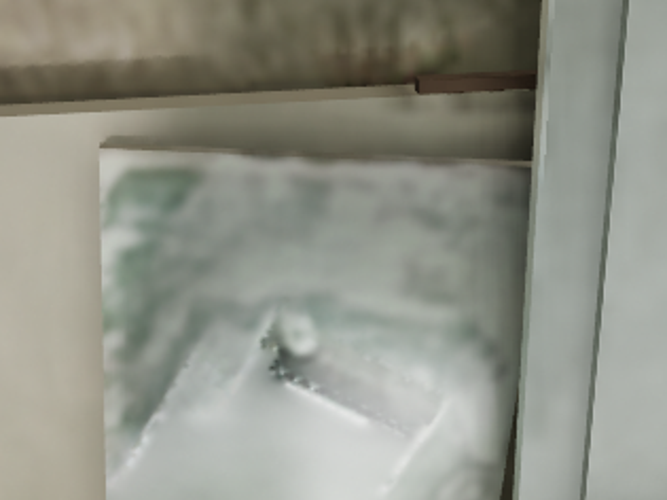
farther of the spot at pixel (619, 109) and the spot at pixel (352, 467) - The spot at pixel (352, 467).
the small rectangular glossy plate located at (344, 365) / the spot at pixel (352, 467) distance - 2.1 centimetres.
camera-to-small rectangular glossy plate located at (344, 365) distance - 19.9 centimetres.
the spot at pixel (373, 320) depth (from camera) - 19.7 centimetres.
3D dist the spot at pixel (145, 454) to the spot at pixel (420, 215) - 6.5 centimetres.
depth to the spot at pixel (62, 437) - 20.1 centimetres.
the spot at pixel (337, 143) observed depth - 18.9 centimetres.
